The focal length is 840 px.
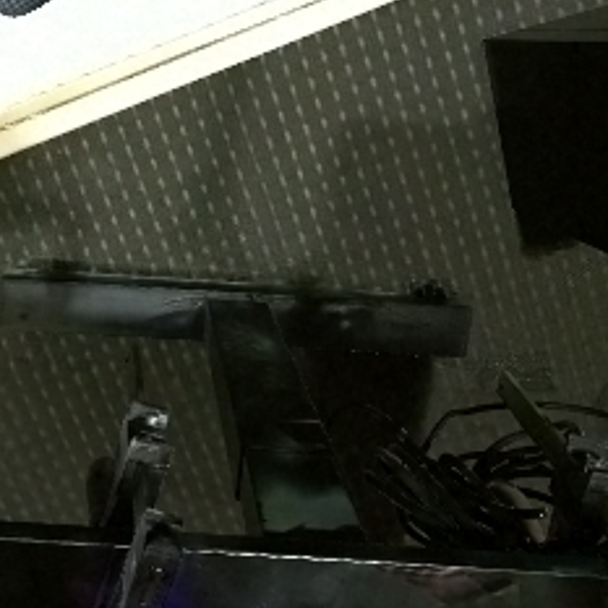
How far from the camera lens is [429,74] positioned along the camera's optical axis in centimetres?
111.0

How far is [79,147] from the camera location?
3.456 ft

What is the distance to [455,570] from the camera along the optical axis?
43.7 centimetres

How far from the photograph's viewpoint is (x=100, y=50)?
734mm

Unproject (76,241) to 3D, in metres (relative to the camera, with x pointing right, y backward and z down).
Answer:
(-0.306, -1.091, -0.085)

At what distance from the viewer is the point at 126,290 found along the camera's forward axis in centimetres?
104.9

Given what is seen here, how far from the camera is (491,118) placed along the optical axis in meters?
1.14

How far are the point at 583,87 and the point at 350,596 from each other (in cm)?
64.9

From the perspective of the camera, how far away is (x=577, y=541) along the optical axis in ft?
1.65

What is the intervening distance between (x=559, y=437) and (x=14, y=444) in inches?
33.19

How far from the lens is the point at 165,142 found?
3.519 feet

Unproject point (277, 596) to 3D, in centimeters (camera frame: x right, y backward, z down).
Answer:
(-1.5, -42.6, 14.1)

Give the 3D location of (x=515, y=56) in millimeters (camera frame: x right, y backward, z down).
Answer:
(248, -1027, -299)

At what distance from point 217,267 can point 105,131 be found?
23.9 centimetres

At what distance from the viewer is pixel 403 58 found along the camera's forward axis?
1.10 m
